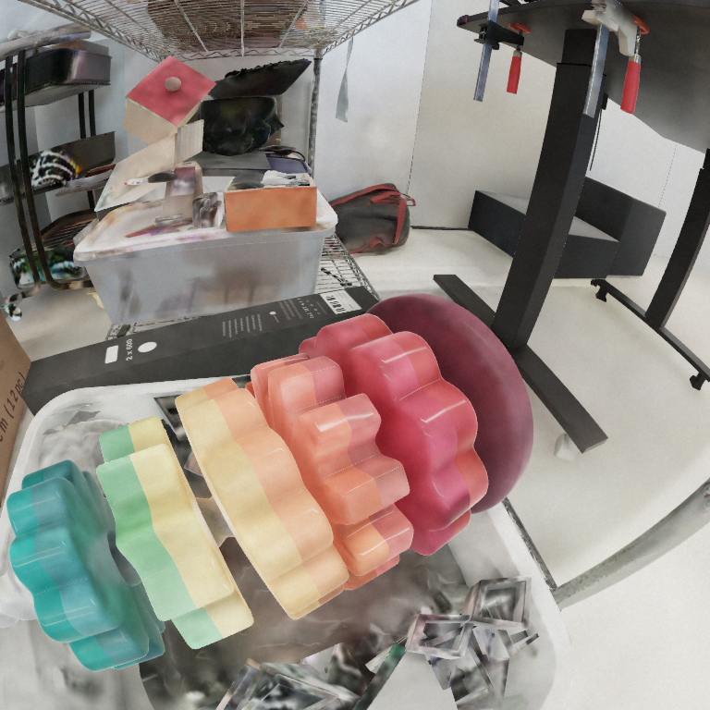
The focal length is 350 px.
Pixel (98,428) is how far from the camera in millimetres?
Answer:
242 millimetres.
please estimate depth for pixel (427,437)
(in millimetres)
Answer:
131 millimetres.
From this vantage point, how far off is the stacking gear at (191,561) in millimetres?
Answer:
100 millimetres.
